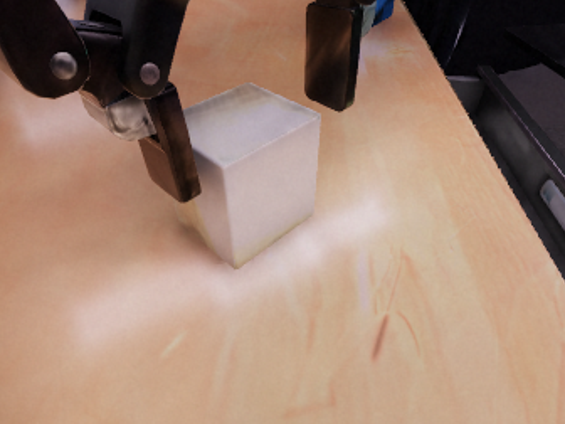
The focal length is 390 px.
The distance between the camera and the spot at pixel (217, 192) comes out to 13 cm.
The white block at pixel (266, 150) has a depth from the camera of 13 cm.
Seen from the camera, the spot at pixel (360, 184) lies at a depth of 19 cm.
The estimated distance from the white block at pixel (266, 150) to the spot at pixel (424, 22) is 158 cm.
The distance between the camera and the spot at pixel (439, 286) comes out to 15 cm.
